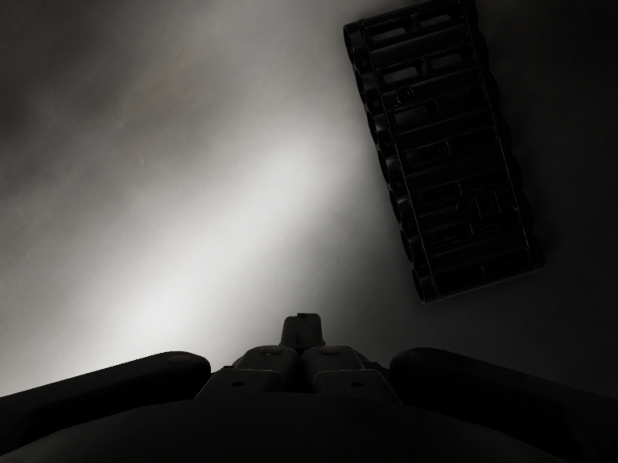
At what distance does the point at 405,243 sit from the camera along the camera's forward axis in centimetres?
30.7

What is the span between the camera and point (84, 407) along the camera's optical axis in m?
0.095

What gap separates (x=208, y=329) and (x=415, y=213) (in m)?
0.127

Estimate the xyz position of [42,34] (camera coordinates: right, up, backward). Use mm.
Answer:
(-140, 104, -299)

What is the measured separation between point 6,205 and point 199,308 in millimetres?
117

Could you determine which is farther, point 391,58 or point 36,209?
point 36,209

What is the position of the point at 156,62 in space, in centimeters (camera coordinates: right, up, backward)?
(-8.1, 9.0, -30.1)

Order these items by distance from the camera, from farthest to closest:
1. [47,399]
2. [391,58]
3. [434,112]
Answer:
[434,112] → [391,58] → [47,399]

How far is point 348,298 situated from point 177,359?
0.667 ft

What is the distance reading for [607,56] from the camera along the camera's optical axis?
30.4cm

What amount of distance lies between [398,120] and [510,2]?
8.6 cm

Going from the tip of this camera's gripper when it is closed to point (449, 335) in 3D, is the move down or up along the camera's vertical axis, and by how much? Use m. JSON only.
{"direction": "down", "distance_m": 0.023}

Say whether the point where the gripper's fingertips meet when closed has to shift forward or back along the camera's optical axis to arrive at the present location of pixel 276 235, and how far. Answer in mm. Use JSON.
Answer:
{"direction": "forward", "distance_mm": 142}

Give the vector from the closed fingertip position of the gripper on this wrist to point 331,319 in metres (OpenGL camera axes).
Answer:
(0.014, -0.014, -0.145)

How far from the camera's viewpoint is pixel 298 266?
0.309 metres

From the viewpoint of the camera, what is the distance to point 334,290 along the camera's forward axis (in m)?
0.310

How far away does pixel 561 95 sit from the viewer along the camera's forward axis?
0.305 metres

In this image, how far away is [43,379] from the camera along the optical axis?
0.311 m

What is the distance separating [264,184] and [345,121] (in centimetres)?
5.5

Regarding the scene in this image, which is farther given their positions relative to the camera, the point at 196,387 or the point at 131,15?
the point at 131,15

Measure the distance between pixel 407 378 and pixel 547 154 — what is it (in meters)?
0.237

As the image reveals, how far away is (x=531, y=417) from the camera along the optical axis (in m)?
0.093

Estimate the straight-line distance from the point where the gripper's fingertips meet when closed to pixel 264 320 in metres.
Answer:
0.147

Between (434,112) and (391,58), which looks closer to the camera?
(391,58)

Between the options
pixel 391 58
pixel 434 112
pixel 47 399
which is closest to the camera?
pixel 47 399

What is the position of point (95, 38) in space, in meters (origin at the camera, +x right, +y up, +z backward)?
(-0.113, 0.102, -0.300)

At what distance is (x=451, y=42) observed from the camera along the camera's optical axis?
0.282 metres
